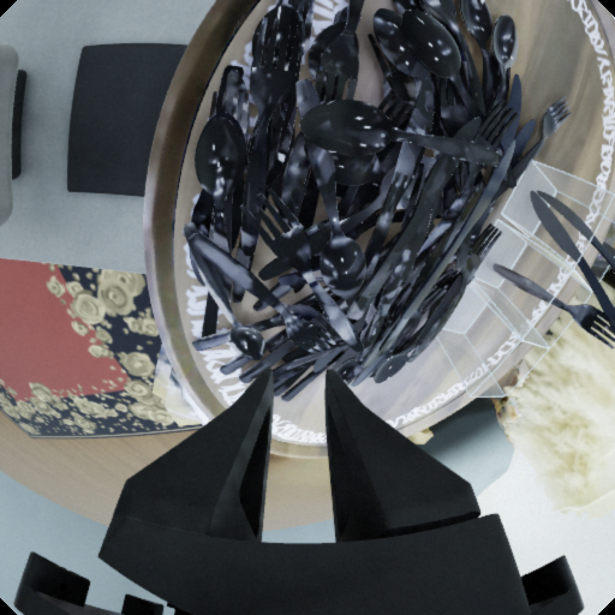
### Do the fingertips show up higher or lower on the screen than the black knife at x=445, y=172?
lower

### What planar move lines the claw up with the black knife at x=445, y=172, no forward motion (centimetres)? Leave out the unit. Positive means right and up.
(9.3, 8.1)

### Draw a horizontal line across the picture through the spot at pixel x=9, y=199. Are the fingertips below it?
yes

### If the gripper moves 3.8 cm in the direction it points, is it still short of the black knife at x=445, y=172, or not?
yes

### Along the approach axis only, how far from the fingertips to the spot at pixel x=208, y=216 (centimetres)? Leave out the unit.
12.0

